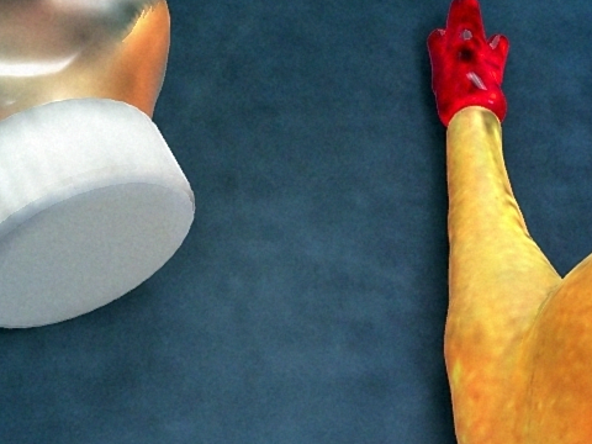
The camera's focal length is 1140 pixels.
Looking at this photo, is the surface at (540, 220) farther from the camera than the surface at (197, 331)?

yes

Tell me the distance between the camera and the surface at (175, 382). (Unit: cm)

19.9 centimeters

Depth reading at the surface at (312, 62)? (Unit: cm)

25.2 centimeters

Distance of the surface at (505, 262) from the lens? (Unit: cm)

20.6 centimeters

